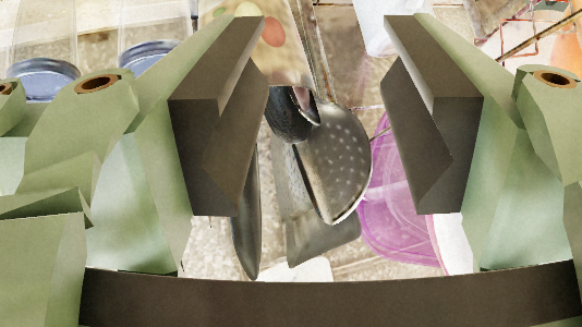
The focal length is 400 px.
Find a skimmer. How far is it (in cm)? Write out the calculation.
Location: (331, 165)
Opposite edges: (312, 94), (353, 209)
Span in pixels = sqrt((353 - 312)^2 + (209 - 94)^2) = 122 px
True span: about 11.5 cm
Depth = focal length * true span / span in pixels = 400 * 11.5 / 122 = 37.7 cm
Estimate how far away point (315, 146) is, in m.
0.381
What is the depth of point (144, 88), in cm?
5.4
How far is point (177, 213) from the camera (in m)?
0.056
